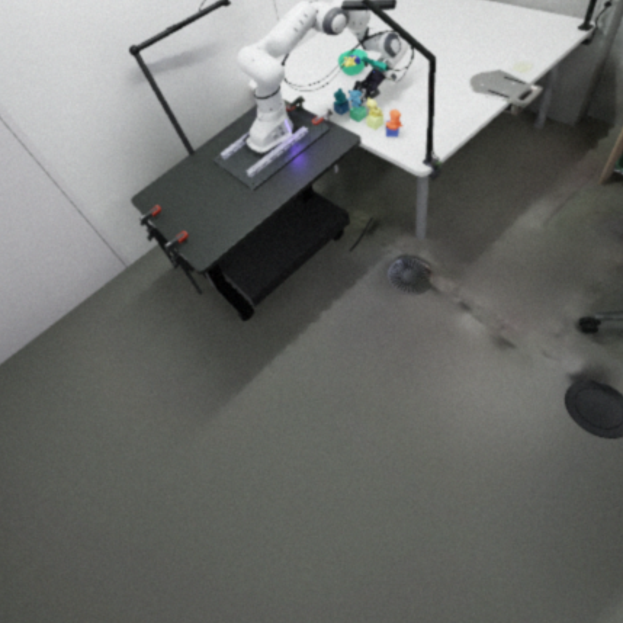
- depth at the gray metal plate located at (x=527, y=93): 1.98 metres
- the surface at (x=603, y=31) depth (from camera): 2.14 metres
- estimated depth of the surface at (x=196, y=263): 1.68 metres
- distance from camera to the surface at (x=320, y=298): 2.38 metres
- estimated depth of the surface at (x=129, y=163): 2.17 metres
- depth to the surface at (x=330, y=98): 2.18 metres
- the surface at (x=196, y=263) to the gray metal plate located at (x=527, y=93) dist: 1.60 metres
